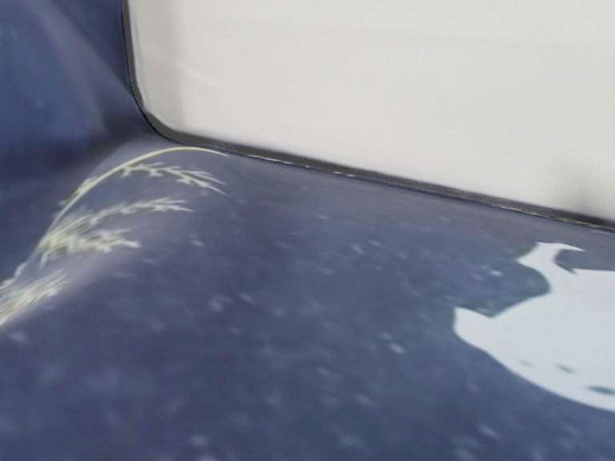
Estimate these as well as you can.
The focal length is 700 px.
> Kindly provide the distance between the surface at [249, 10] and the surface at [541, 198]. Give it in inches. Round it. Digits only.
9
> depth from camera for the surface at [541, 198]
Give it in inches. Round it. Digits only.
16
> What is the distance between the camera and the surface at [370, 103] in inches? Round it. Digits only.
17
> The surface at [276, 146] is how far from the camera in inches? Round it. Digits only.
19
